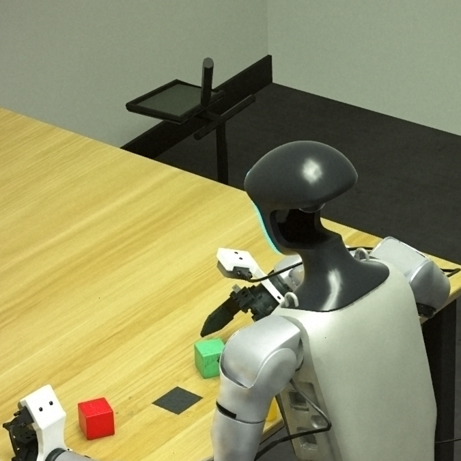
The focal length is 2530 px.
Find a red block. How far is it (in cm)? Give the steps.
Location: (98, 425)
Endpoints: (92, 400), (100, 437)
Span in pixels = sqrt((100 - 92)^2 + (437 - 400)^2) = 38 px
Physical span ≈ 5.4 cm
Distance from the camera = focal length * physical span / span in pixels = 2530 * 5.4 / 38 = 359.5 cm
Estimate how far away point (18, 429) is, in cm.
344.4
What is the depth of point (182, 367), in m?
3.68
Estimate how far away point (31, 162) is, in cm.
425.1
